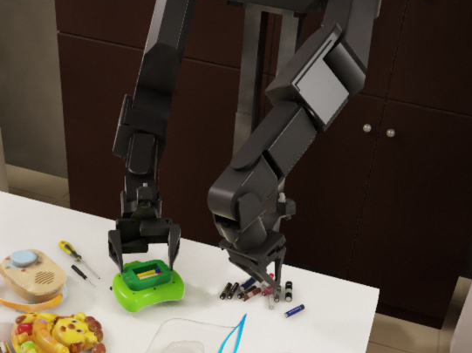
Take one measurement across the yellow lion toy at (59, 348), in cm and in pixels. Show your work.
Physical size ≈ 13.8 cm
Edges: (13, 348), (105, 348)
Size in pixels = 105 - 13 = 92 px
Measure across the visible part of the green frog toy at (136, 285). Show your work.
Physical size ≈ 12.0 cm
Edges: (113, 293), (178, 273)
Size in pixels = √((178 - 113)² + (293 - 273)²) = 68 px
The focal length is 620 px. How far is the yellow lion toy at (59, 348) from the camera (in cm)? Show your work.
Distance from the camera = focal length · physical size / size in pixels = 620 · 13.8 / 92 = 93.0 cm
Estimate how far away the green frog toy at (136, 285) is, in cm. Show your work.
Distance from the camera = focal length · physical size / size in pixels = 620 · 12.0 / 68 = 109.4 cm
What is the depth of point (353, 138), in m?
2.106
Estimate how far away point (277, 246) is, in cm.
99.9
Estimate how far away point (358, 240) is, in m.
2.300
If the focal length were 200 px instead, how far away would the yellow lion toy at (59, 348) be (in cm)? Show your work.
Distance from the camera = focal length · physical size / size in pixels = 200 · 13.8 / 92 = 30.0 cm
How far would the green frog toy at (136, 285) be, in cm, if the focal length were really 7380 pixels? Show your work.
Distance from the camera = focal length · physical size / size in pixels = 7380 · 12.0 / 68 = 1302.4 cm
